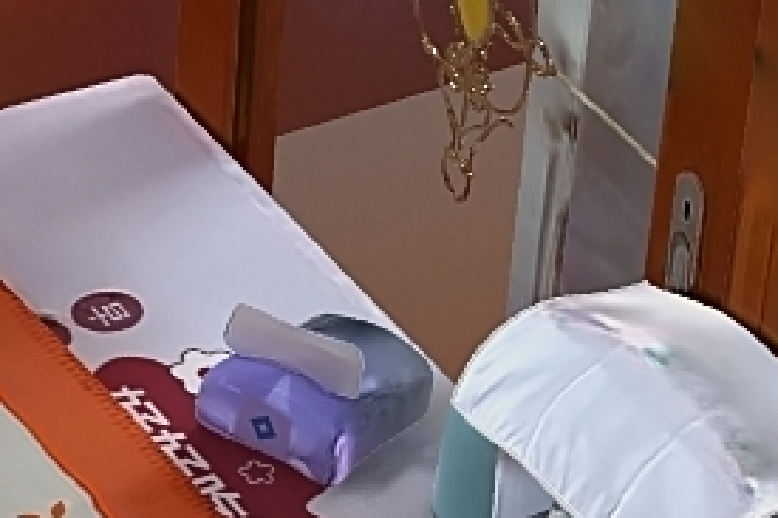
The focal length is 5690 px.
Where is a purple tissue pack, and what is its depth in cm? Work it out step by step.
Position in the image: (360, 389)
Endpoints: (226, 343), (404, 432)
Apparent size = sqrt((404 - 226)**2 + (432 - 343)**2) = 199 px
True size ~ 16.6 cm
Distance from the camera = focal length * true size / apparent size = 5690 * 16.6 / 199 = 474.6 cm
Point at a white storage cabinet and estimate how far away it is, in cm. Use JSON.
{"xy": [731, 510], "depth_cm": 427.7}
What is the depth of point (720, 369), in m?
4.38
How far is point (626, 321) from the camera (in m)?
4.42
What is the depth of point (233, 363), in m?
4.70
